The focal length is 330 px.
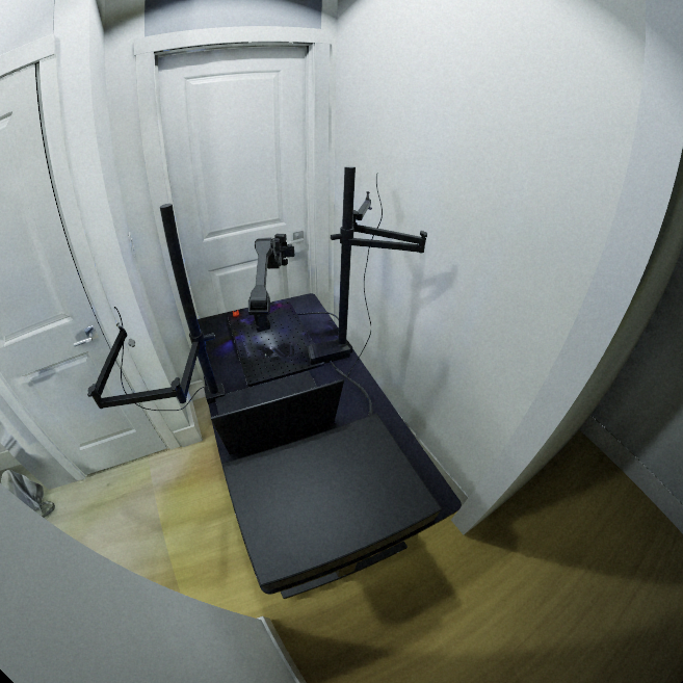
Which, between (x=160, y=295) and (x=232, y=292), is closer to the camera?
(x=160, y=295)

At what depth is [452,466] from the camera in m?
1.527

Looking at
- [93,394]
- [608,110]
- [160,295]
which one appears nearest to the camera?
[608,110]

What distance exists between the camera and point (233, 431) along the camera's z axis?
844 mm

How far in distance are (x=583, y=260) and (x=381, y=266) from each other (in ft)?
3.339

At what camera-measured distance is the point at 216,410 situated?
1078 millimetres

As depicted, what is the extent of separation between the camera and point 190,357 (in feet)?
2.904

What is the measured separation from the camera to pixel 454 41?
71.7 centimetres

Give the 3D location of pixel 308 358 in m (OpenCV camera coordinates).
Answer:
(-0.128, 0.064, 1.278)

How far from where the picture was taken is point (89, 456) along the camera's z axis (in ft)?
4.896

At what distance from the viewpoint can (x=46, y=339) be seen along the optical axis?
105.0cm

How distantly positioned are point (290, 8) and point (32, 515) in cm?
192.7

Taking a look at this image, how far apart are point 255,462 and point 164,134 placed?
1.483m

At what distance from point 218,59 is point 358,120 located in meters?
0.755

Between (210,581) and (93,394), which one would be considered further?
(210,581)

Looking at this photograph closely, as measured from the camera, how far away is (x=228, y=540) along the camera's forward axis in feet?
4.628

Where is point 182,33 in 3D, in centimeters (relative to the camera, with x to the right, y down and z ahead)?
(-69.8, -131.4, 88.2)
